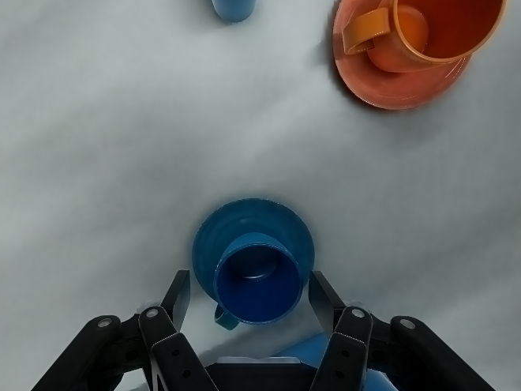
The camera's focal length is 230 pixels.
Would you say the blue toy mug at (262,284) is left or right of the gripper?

Relative to the end effector, the blue toy mug at (262,284) falls on the right.

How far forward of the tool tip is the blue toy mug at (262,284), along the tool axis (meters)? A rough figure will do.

Along the tool axis, the blue toy mug at (262,284) sits beyond the tool tip by 0.02 meters.

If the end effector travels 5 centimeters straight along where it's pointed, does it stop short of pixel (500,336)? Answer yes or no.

no

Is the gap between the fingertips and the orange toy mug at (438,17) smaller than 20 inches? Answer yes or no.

yes

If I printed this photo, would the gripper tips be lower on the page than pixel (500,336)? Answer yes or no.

No.

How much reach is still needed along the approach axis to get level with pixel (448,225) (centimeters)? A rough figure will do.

The gripper's remaining advance to be level with pixel (448,225) is 3 centimeters.

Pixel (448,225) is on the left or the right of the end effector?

In this image, pixel (448,225) sits on the gripper's right.

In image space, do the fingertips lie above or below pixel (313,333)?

The fingertips appear above pixel (313,333) in the camera image.

